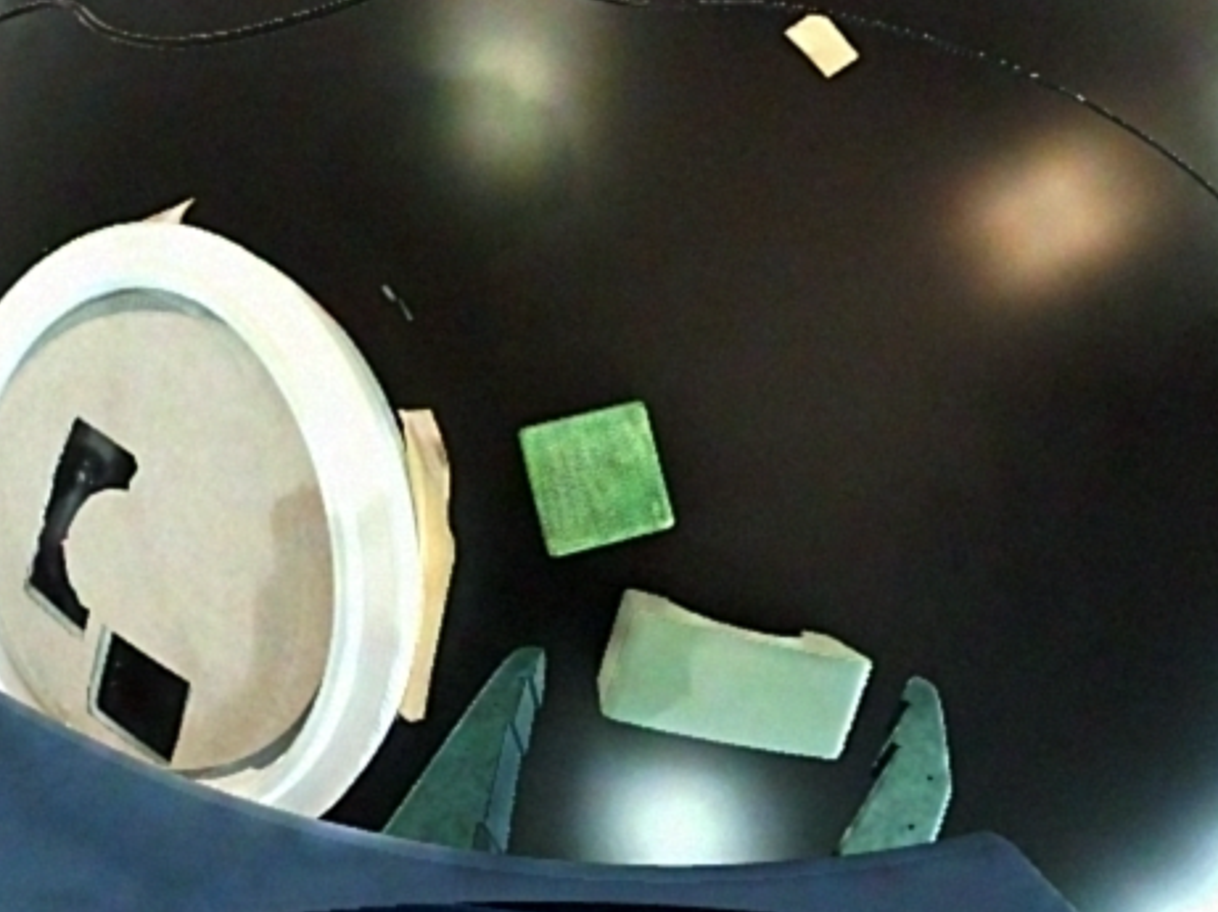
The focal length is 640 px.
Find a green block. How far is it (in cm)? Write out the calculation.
Position in the image: (603, 456)
Edge pixels: (579, 415), (611, 541)
Size in pixels = sqrt((611 - 579)^2 + (541 - 415)^2) = 130 px
Physical size ≈ 2.9 cm
Distance = focal length * physical size / size in pixels = 640 * 2.9 / 130 = 14.3 cm
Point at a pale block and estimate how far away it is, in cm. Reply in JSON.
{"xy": [675, 667], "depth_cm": 13.5}
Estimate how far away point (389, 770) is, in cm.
15.0
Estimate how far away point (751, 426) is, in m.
0.174
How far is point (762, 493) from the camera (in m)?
0.172
